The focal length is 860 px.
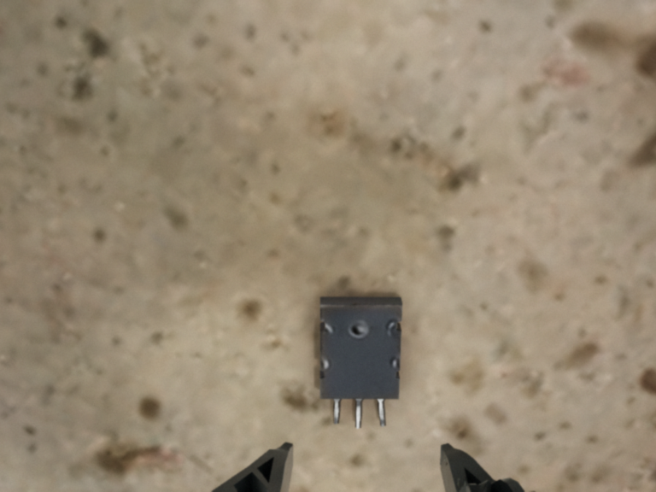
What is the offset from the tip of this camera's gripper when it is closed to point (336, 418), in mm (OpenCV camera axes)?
(-5, 3, 49)

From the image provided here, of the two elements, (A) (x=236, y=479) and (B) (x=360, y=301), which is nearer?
(A) (x=236, y=479)

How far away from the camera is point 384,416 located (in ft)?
0.71

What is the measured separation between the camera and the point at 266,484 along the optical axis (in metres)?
0.14

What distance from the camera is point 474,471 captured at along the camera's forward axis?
156mm

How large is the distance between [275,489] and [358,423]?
0.246 feet

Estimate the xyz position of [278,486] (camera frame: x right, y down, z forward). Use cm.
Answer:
(-0.8, 4.1, 14.6)

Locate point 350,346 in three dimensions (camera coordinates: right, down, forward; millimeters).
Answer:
(5, 24, 208)

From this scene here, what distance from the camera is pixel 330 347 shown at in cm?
20.8

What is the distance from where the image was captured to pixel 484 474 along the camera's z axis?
0.506ft

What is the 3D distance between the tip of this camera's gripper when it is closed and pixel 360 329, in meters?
0.04

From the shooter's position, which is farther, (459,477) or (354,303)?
(354,303)

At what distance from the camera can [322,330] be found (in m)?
0.21

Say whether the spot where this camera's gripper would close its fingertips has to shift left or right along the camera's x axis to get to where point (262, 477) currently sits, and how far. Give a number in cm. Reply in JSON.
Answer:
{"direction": "left", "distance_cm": 1.9}

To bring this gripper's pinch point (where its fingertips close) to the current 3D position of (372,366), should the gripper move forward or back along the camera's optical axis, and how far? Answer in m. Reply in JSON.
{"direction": "forward", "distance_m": 0.042}

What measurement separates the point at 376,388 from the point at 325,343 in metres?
0.02

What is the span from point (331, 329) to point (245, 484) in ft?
0.21

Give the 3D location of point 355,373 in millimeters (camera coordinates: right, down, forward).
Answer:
(7, 31, 210)

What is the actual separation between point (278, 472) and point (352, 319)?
0.201 ft

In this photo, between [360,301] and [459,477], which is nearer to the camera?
[459,477]

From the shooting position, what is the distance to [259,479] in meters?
0.15

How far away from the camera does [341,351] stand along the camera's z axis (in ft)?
0.68

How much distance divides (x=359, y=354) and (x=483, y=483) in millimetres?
66

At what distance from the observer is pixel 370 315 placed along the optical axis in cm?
20.5
